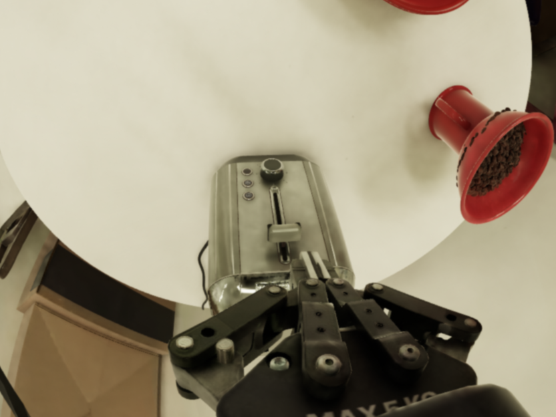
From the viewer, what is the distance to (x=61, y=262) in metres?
0.64

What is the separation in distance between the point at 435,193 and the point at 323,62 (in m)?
0.33

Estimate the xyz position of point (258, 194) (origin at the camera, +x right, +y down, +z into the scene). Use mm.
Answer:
(-20, -14, 285)

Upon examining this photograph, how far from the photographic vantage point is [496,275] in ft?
1.80

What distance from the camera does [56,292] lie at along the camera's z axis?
586 mm

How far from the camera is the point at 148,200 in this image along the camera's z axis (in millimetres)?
367

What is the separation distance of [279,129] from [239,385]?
292mm

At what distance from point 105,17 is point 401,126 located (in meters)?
0.38

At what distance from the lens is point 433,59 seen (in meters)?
0.27

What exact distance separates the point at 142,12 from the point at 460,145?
0.39 m

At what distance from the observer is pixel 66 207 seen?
0.35 metres

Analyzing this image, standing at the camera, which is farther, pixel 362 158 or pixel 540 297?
pixel 540 297

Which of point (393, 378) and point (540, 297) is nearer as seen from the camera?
point (393, 378)

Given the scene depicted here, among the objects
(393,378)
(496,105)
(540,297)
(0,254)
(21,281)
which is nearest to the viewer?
(393,378)

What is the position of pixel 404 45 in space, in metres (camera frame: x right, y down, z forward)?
(0.151, -0.187, 0.253)

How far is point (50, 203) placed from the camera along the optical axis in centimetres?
34.0

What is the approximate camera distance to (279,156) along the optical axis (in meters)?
0.33
